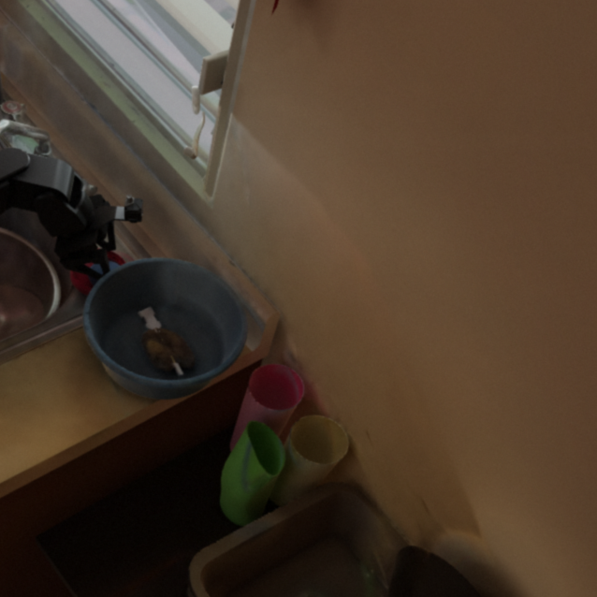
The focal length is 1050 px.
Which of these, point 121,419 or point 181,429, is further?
point 181,429

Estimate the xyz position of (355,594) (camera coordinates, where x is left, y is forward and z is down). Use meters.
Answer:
(-0.085, 1.585, 0.445)

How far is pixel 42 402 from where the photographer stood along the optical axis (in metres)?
1.484

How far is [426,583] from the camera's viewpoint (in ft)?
4.629

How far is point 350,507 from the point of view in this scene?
63.45 inches

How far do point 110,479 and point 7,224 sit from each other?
0.510 meters

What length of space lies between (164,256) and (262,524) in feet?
1.528

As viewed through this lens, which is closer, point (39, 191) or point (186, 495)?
point (39, 191)

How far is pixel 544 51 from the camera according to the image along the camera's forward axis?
41.00 inches

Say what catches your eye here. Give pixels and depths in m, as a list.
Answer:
- green cup (240, 473): 1.513 m
- blue basin (206, 302): 1.621 m
- chrome tap spout (41, 136): 1.676 m

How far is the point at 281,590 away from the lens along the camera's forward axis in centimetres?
156.4

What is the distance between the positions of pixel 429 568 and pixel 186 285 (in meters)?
0.556

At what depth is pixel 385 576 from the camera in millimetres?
1599

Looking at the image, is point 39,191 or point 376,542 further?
point 376,542

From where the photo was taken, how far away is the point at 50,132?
1.849 meters

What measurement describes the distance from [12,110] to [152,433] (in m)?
0.602

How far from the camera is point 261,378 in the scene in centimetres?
162.2

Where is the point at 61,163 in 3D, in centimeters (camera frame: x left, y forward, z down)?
(33.6, 149.6, -19.2)
